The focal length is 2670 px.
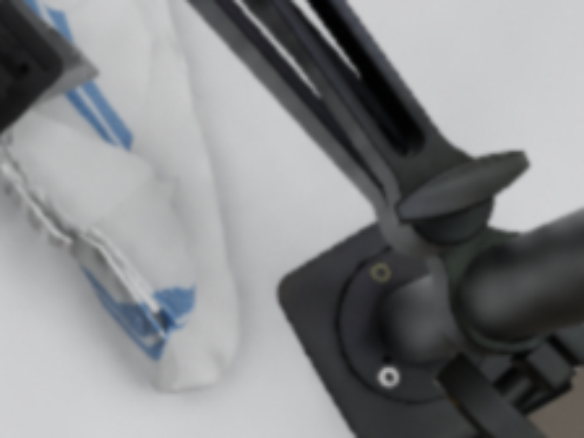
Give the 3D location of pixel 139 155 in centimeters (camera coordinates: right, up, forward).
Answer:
(-5.4, 2.2, 93.8)

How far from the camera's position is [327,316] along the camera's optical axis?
3.114 feet

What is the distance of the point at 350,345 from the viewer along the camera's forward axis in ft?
3.095

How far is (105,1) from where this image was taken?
3.078ft

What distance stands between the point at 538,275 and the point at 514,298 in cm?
3.8

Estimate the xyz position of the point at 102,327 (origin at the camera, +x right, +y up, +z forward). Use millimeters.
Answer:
(-67, -38, 946)

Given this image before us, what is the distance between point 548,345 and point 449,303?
0.031 meters

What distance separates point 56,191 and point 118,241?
0.026 metres

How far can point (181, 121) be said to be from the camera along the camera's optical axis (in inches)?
37.08

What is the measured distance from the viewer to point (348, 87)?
71.5 centimetres

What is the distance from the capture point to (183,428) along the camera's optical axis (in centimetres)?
94.6

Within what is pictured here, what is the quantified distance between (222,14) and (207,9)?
0.015 m

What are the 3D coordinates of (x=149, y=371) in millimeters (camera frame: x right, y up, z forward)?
(-49, -52, 913)

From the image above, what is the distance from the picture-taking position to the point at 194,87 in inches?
37.54

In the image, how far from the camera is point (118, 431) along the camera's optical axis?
3.095 feet

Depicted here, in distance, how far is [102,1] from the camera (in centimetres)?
93.8
